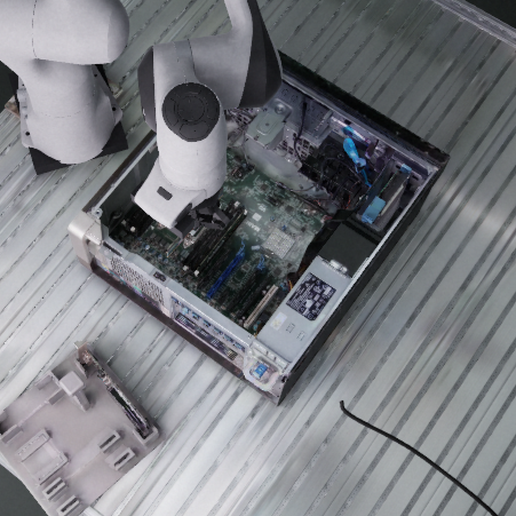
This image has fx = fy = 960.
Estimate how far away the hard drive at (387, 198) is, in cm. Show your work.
Physical size ≈ 11.0 cm
Edges: (371, 224), (409, 167)
Apparent size = √((409 - 371)² + (224 - 167)²) = 69 px
Depth = focal length × physical size / apparent size = 960 × 11.0 / 69 = 153.0 cm
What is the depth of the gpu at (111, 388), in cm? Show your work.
Physical size ≈ 17.9 cm
Edges: (76, 341), (145, 434)
Apparent size = √((145 - 76)² + (434 - 341)²) = 116 px
Depth = focal length × physical size / apparent size = 960 × 17.9 / 116 = 148.1 cm
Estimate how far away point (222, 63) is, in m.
1.19
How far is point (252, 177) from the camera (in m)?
1.69
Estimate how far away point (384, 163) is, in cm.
161.6
